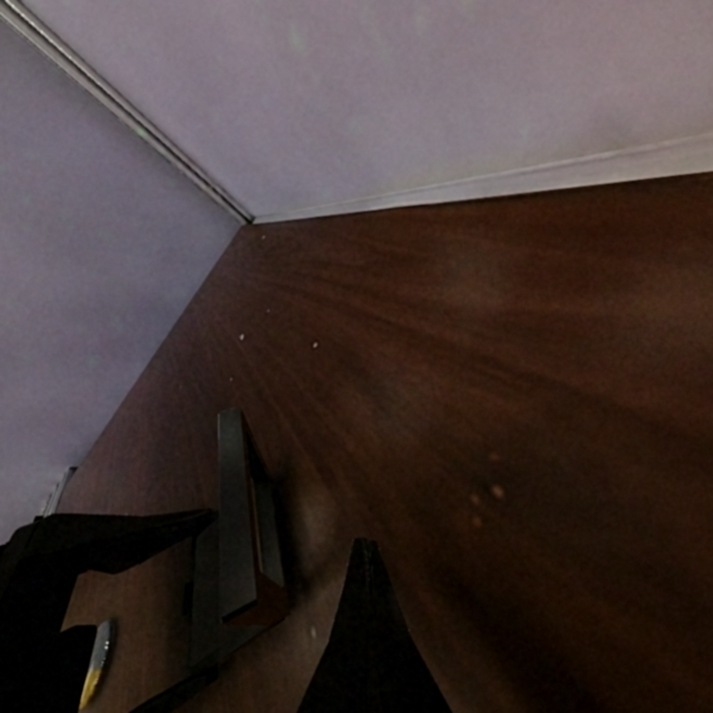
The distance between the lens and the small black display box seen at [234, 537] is 71 mm.
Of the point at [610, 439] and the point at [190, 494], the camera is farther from the point at [190, 494].
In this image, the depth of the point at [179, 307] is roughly 585 mm.
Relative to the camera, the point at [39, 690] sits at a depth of 116 mm.
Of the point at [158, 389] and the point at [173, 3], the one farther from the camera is the point at [158, 389].
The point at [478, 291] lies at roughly 123 mm from the camera.
